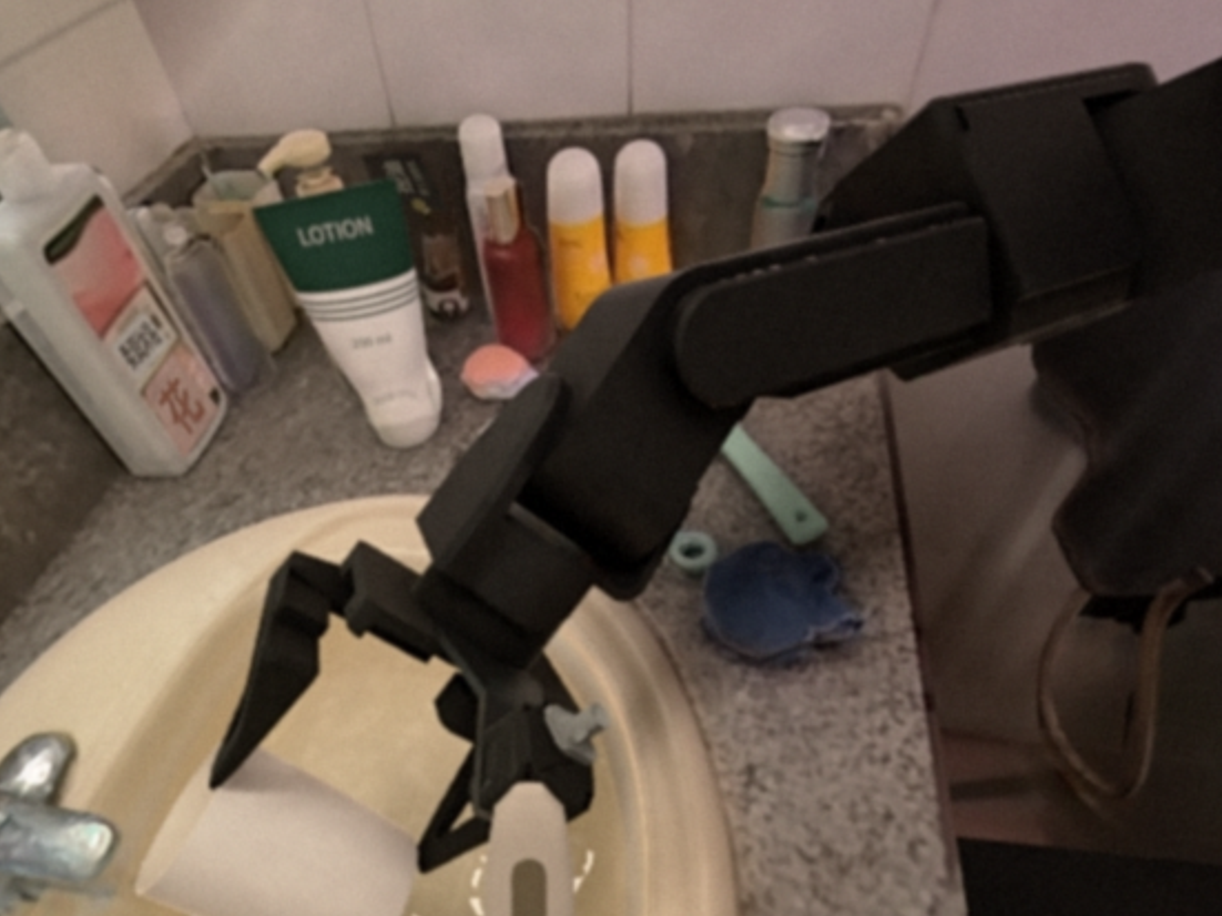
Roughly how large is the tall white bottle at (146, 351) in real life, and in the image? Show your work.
True size ≈ 20.5 cm
Opposite edges: (34, 202), (209, 434)
Size in pixels = √((209 - 34)² + (434 - 202)²) = 291 px
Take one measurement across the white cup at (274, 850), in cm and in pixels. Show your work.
True size ≈ 10.9 cm
Opposite edges: (171, 809), (405, 903)
Size in pixels = √((405 - 171)² + (903 - 809)²) = 252 px
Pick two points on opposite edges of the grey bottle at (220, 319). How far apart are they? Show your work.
True size ≈ 12.7 cm
Opposite edges: (187, 253), (256, 390)
Size in pixels = √((256 - 187)² + (390 - 253)²) = 153 px
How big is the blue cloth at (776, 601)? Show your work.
True size ≈ 6.5 cm
Opposite edges: (762, 539), (787, 647)
Size in pixels = √((787 - 762)² + (647 - 539)²) = 111 px
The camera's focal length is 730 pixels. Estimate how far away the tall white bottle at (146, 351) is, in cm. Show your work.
Distance = focal length × true size / size in pixels = 730 × 20.5 / 291 = 51.4 cm
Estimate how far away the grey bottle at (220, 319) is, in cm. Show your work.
Distance = focal length × true size / size in pixels = 730 × 12.7 / 153 = 60.6 cm
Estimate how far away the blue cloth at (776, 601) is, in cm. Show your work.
Distance = focal length × true size / size in pixels = 730 × 6.5 / 111 = 42.7 cm
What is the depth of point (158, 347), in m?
0.55
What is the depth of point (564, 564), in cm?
25.4
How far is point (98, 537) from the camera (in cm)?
55.1
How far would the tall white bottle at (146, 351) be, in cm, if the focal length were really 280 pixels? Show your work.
Distance = focal length × true size / size in pixels = 280 × 20.5 / 291 = 19.7 cm
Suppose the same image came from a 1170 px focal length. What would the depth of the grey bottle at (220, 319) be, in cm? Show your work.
Distance = focal length × true size / size in pixels = 1170 × 12.7 / 153 = 97.1 cm
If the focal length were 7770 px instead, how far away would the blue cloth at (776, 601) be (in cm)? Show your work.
Distance = focal length × true size / size in pixels = 7770 × 6.5 / 111 = 455.0 cm
